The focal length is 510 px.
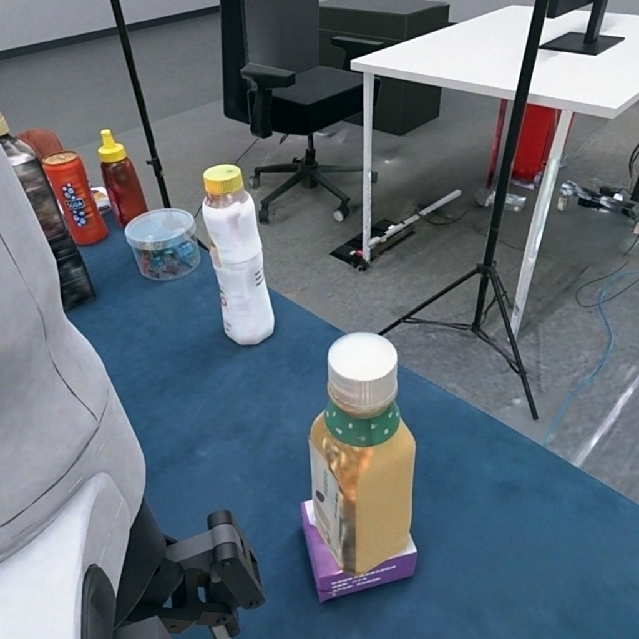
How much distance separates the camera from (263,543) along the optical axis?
1.475 ft

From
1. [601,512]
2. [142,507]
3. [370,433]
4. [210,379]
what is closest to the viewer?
[142,507]

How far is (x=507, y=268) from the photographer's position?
6.482 ft

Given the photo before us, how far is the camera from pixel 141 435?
1.796ft

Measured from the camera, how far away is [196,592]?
254mm

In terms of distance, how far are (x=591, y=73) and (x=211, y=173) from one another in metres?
1.209

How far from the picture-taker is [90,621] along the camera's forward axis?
0.135 meters

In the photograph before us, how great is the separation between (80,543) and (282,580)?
0.328 m

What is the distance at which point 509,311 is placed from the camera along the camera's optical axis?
5.837 ft

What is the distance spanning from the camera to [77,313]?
28.22 inches

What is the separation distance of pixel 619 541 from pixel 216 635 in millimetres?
351

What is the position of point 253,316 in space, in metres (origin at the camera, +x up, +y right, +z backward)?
(0.004, -0.080, -0.621)

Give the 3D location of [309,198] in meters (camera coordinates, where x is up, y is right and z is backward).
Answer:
(0.594, -0.048, -2.509)

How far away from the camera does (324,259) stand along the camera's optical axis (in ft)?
6.860

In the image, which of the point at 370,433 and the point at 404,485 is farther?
the point at 404,485

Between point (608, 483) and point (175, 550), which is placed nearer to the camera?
point (175, 550)

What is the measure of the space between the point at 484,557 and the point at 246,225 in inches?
15.39
